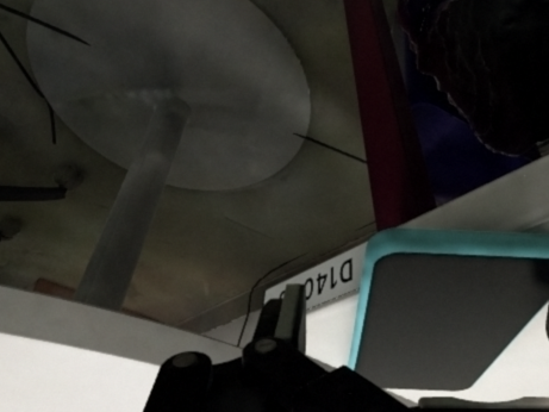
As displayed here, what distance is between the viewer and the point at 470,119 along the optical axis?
0.518 meters

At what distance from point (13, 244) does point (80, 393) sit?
1.506 metres

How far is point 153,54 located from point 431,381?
87.6 centimetres

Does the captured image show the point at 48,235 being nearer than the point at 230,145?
No

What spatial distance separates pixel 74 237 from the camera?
1.554 metres

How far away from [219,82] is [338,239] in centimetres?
65.3

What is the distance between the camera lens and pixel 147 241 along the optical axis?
152.3 cm

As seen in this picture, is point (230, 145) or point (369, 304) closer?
point (369, 304)

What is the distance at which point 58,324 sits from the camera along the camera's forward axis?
250 millimetres

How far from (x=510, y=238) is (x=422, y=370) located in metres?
0.109

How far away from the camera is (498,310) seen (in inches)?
6.13

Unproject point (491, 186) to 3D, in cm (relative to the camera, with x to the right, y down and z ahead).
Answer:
(8.2, -0.7, 15.3)

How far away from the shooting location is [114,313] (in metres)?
0.265

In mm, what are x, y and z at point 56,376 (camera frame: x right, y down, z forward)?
(-130, 107, 288)

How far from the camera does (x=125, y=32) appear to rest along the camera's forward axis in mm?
919

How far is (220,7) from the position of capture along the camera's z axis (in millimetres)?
858
